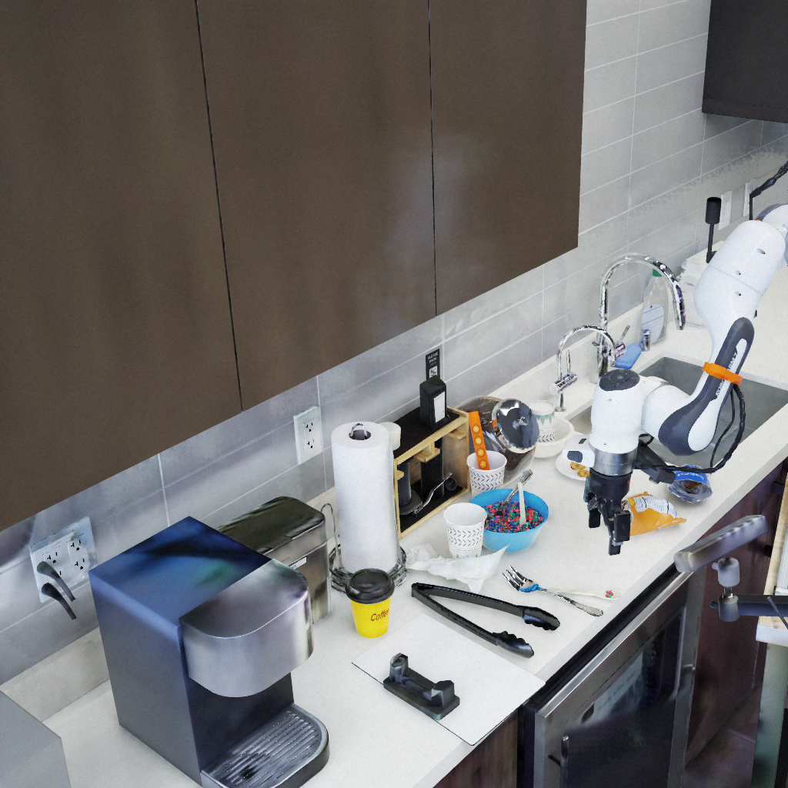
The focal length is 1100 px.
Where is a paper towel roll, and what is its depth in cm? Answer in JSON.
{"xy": [369, 526], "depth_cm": 213.0}
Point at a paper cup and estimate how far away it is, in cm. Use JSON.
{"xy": [467, 539], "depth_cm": 220.2}
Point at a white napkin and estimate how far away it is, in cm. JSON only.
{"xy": [439, 565], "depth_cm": 221.9}
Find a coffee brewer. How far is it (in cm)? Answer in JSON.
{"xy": [168, 606], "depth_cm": 164.8}
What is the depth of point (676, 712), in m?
2.445
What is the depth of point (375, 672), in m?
1.971
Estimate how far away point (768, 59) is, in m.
2.975
